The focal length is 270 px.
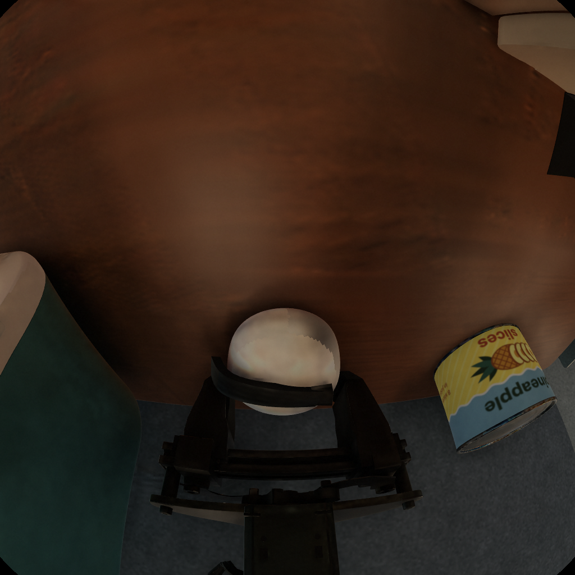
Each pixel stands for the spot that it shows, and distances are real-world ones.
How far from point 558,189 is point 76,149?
0.567ft

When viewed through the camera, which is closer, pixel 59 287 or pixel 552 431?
pixel 59 287

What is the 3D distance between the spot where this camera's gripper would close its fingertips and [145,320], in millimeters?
70

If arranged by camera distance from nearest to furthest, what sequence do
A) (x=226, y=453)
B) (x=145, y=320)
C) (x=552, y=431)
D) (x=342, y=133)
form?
(x=342, y=133)
(x=226, y=453)
(x=145, y=320)
(x=552, y=431)

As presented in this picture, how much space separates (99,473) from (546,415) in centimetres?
31.7

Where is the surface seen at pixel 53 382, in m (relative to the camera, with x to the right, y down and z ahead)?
(-0.077, 0.031, 0.062)

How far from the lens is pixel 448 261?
0.292ft

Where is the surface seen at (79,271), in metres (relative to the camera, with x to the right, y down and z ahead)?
(-0.085, -0.007, 0.089)

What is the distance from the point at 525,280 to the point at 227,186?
13.6cm

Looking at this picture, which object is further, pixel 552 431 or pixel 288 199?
pixel 552 431

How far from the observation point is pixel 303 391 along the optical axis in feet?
0.297

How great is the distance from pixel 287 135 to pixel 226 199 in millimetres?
25

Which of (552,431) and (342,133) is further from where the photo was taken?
(552,431)

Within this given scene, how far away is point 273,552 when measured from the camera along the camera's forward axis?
0.052 metres

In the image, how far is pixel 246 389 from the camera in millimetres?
88

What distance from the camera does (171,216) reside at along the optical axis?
0.076 meters

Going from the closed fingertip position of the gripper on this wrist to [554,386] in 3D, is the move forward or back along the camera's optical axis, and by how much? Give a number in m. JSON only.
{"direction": "forward", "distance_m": 0.062}

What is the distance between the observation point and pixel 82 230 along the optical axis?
0.252 ft

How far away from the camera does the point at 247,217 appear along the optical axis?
78mm

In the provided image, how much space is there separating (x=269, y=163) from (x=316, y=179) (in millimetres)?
14

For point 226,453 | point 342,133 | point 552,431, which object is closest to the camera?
point 342,133

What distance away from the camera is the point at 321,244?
8.5 cm

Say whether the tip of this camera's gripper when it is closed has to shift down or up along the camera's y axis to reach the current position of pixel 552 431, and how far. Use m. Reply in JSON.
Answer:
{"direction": "down", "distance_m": 0.081}

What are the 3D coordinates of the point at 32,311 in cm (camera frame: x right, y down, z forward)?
(-7.9, 0.8, 5.8)

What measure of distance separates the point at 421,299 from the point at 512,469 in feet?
0.565

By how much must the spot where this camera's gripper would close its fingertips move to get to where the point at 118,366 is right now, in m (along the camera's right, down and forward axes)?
(-0.100, 0.004, 0.011)

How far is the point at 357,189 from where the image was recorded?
7.2 cm
